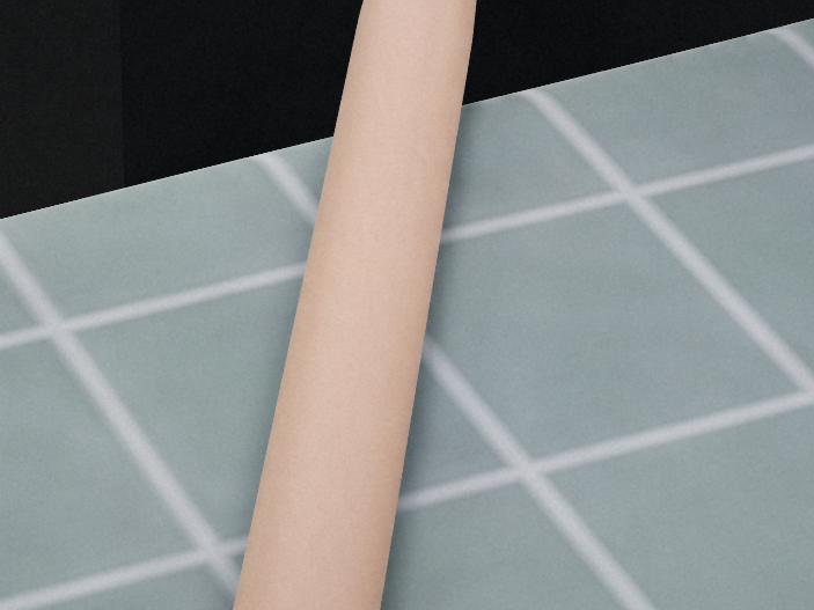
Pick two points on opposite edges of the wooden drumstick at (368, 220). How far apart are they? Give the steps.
Real size ≈ 1.5 cm
Endpoints: (317, 210), (439, 236)
Size in pixels = sqrt((439 - 317)^2 + (236 - 210)^2) = 125 px
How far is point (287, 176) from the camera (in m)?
0.513
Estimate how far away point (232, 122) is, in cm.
65.9
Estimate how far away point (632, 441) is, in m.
0.468
